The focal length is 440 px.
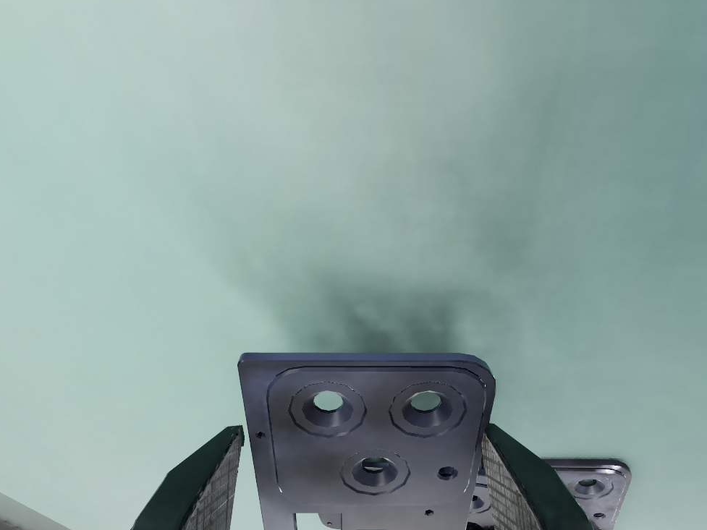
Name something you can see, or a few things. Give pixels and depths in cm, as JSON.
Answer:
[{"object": "dark plate", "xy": [305, 447], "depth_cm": 9.3}]

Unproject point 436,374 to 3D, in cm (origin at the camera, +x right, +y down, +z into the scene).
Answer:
(1.6, 2.1, 8.4)

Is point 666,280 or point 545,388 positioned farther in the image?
point 545,388

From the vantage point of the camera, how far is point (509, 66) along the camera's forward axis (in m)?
0.09

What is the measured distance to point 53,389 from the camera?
16.1 cm

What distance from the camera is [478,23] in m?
0.08

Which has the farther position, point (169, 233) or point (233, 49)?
point (169, 233)

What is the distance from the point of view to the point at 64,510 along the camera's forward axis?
0.714 ft

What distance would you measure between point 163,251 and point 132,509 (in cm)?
15.9

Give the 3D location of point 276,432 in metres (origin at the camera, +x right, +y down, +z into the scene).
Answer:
(-0.016, 0.035, 0.091)

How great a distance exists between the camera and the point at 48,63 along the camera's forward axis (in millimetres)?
95

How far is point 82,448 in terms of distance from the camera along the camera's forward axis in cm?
18.3

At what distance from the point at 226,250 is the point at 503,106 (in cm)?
7.5

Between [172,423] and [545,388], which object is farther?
[172,423]

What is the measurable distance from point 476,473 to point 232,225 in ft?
0.27

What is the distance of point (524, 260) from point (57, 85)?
114 mm

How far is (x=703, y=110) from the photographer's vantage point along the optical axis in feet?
0.28

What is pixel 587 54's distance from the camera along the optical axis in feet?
0.27
